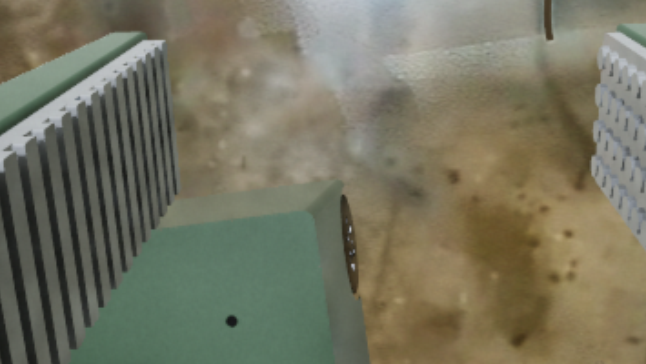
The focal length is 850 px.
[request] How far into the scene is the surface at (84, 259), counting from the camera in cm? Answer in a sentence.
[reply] The camera is 8.5 centimeters from the surface at (84, 259).
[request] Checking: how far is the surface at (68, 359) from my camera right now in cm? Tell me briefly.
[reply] Roughly 8.1 centimeters.
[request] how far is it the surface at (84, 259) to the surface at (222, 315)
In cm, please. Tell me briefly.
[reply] Close to 77.4 centimeters.
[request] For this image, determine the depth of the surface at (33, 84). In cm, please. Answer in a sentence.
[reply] It's 8.9 centimeters away.
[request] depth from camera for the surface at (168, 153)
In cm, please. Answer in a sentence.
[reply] I'd say 11.8 centimeters.
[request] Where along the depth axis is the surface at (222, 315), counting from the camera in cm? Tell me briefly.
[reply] Roughly 84.6 centimeters.
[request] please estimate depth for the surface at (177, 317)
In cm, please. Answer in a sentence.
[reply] It's 85.3 centimeters away.
